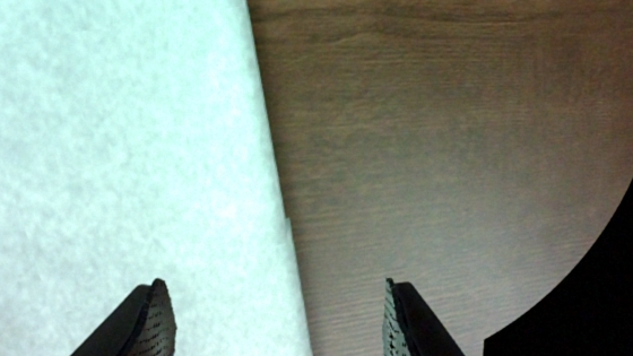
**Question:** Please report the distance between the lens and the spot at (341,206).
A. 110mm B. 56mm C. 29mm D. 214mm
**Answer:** D

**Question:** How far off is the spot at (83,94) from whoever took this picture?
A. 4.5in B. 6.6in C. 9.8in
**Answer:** B

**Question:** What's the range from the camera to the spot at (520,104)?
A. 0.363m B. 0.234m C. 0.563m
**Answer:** B

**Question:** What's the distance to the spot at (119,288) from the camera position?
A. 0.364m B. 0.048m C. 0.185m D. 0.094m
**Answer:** C

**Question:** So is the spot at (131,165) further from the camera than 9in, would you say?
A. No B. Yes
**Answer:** A

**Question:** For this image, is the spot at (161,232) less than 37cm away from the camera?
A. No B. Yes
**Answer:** B

